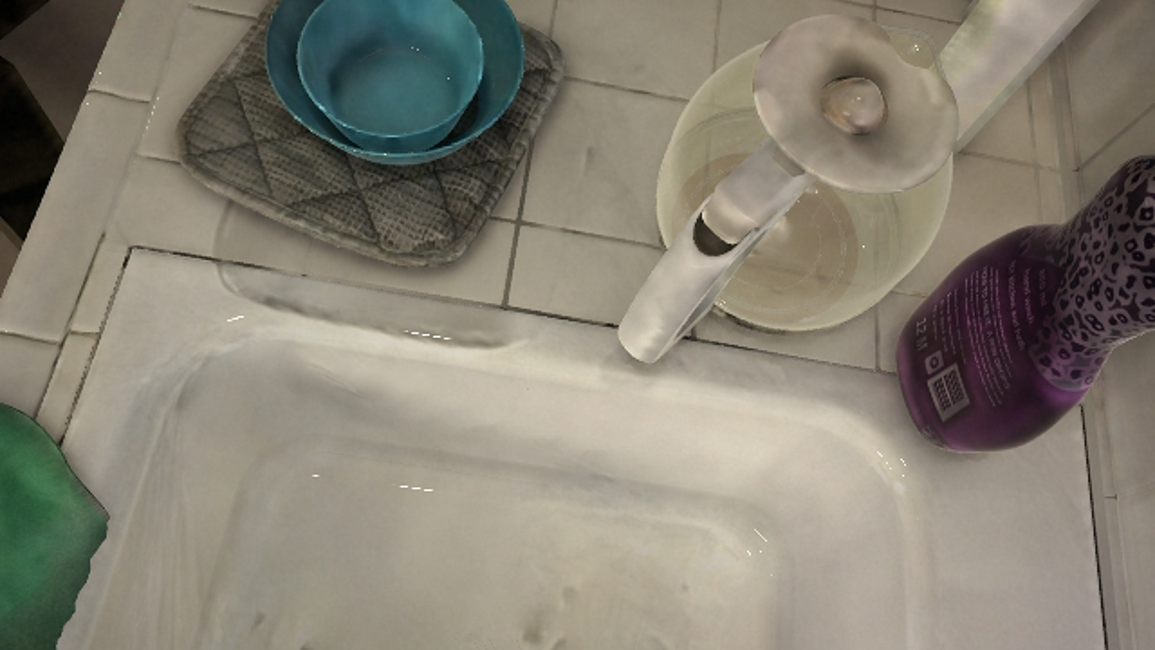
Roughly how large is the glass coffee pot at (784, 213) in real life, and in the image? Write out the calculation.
Actual span ≈ 16.9 cm
Edge pixels: (765, 333), (848, 14)
Span in the image = √((848 − 765)² + (333 − 14)²) = 330 px
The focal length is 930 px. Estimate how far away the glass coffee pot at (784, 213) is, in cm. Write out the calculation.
Depth = focal length × actual span ÷ span in the image = 930 × 16.9 ÷ 330 = 47.6 cm
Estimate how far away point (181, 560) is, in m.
0.553
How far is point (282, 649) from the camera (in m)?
0.627
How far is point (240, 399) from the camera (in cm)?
56.5
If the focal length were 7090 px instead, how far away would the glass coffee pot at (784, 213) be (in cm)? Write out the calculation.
Depth = focal length × actual span ÷ span in the image = 7090 × 16.9 ÷ 330 = 363.1 cm
